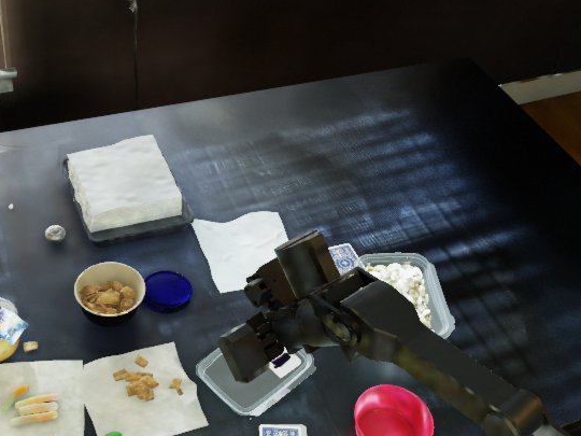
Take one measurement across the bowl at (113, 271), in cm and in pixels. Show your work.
Actual size ≈ 11.3 cm
Edges: (74, 294), (145, 294)
Size in pixels = 145 − 74 = 71 px
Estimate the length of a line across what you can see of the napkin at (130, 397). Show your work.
Actual size ≈ 17.1 cm
Edges: (86, 408), (195, 383)
Size in pixels = √((195 − 86)² + (408 − 383)²) = 112 px
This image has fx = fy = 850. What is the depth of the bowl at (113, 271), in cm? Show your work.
Depth = focal length × actual size ÷ size in pixels = 850 × 11.3 ÷ 71 = 135.3 cm
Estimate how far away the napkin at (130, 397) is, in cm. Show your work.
Depth = focal length × actual size ÷ size in pixels = 850 × 17.1 ÷ 112 = 129.8 cm
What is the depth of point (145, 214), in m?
1.531
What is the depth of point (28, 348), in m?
1.345
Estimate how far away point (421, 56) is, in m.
2.913
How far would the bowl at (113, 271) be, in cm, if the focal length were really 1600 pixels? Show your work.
Depth = focal length × actual size ÷ size in pixels = 1600 × 11.3 ÷ 71 = 254.6 cm
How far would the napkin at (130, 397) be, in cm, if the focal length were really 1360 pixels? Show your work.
Depth = focal length × actual size ÷ size in pixels = 1360 × 17.1 ÷ 112 = 207.6 cm
